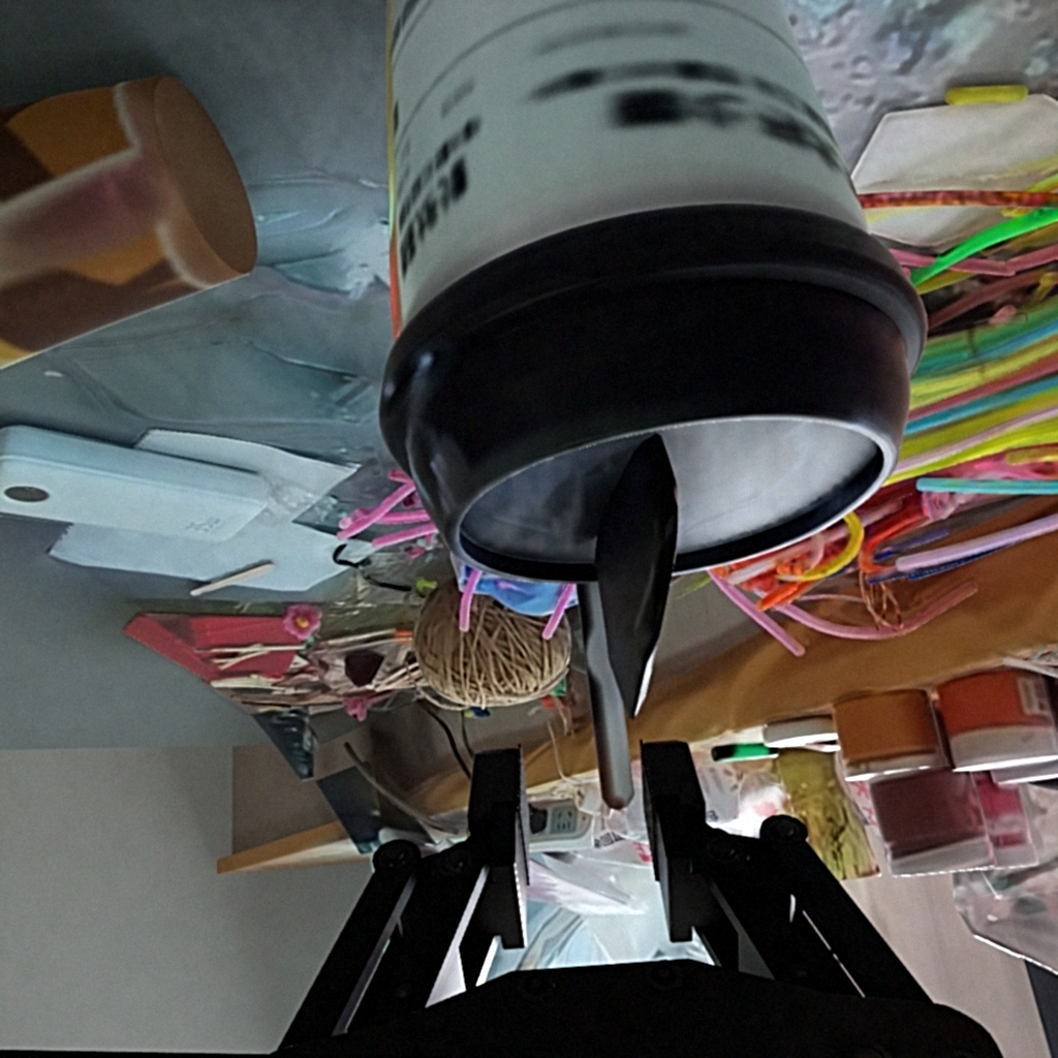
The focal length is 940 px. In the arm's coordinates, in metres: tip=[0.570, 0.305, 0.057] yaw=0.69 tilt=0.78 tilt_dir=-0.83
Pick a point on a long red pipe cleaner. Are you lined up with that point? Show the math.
Long red pipe cleaner: pixel (1025, 199)
Spot straight below the gripper: (552, 516)
Error right in the image ≈ 0.185 m
Error up in the image ≈ -0.104 m (measured in the arm's xy plane; from this camera angle, the point appears above the landing spot)
Image right, in the arm's axes = (cos(yaw), sin(yaw)) = (cos(0.69), sin(0.69)) = (0.771, 0.637)
Image up, in the arm's axes = (-sin(yaw), cos(yaw)) = (-0.637, 0.771)
Move = error right × image right + error up × image up = 0.185 × (0.771, 0.637) + (-0.104) × (-0.637, 0.771) = (0.209, 0.038) m
Target = tip + move = (0.570, 0.305) + (0.209, 0.038) = (0.779, 0.343) m
Distance to move = √(0.209² + 0.038²) = 0.212 m
Lined up (within 0.02 m)? 0.212 ≥ 0.02, so no
